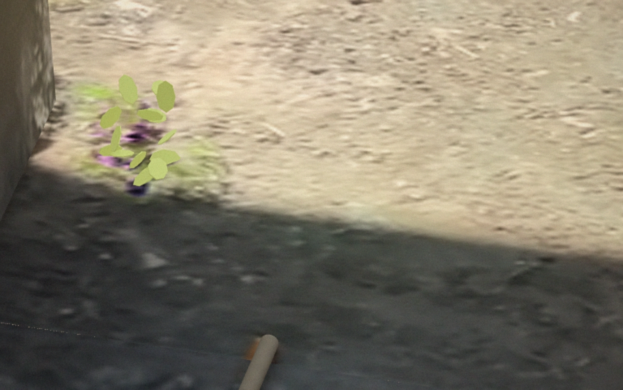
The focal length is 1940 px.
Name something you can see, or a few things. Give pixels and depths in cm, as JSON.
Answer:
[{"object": "beige cylindrical rod", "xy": [266, 351], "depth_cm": 81.3}]

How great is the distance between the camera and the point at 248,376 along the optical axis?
799 millimetres

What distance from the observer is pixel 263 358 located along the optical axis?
0.809 meters

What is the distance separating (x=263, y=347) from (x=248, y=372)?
1.7cm

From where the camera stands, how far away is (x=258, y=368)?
0.804 meters

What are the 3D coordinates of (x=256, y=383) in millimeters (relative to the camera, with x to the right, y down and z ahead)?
(-22, 77, 797)

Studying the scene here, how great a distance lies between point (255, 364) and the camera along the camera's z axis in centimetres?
80.5

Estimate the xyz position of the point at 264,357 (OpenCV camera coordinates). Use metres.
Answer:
(-0.020, 0.068, 0.810)

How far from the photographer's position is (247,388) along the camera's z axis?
2.600ft

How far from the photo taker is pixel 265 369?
0.807m

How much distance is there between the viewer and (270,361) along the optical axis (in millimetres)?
812

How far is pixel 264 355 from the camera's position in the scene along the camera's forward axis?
0.811 meters
